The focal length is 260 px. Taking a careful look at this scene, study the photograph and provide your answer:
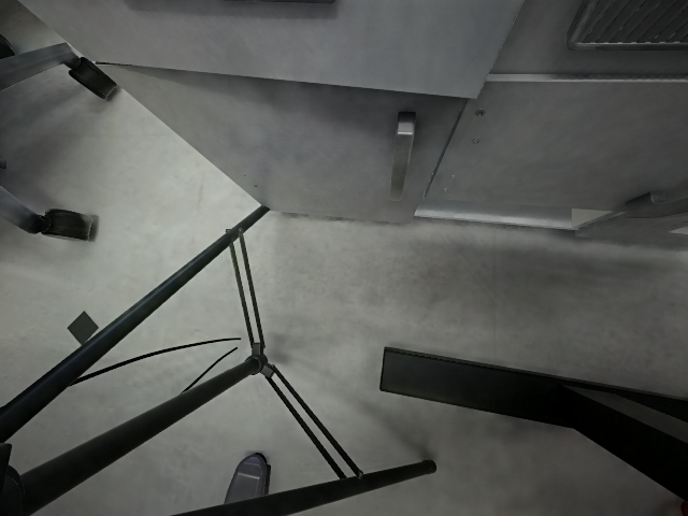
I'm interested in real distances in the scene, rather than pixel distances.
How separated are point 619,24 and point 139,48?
9.95 inches

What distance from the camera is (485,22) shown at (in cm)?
10.5

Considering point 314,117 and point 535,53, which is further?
point 314,117

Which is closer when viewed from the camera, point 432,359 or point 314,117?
point 314,117

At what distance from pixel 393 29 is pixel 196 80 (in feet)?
0.483

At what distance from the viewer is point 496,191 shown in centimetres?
28.8

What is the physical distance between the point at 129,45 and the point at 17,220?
59.9 centimetres

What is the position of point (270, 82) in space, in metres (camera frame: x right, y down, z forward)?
(-0.050, -0.120, 0.178)

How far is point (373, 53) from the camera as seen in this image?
12.9 centimetres

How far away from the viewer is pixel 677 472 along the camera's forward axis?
23.7 centimetres

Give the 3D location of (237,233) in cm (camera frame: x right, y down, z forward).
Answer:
(-15.2, -3.4, 36.9)

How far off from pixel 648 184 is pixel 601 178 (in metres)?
0.042

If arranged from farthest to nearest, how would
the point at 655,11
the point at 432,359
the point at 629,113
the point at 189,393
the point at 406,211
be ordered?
the point at 432,359 → the point at 406,211 → the point at 189,393 → the point at 629,113 → the point at 655,11

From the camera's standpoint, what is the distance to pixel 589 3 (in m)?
0.109

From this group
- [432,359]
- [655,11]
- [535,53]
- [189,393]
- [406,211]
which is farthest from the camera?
[432,359]

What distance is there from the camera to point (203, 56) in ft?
0.508

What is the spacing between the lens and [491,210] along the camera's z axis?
1.373 feet

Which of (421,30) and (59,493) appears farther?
(59,493)

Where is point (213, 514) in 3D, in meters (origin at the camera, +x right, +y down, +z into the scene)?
(-0.089, 0.174, 0.177)

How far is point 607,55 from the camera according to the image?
13.5 cm

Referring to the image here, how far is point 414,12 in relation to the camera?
0.352 feet

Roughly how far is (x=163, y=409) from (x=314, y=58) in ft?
0.971

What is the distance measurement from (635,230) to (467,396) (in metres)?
0.326
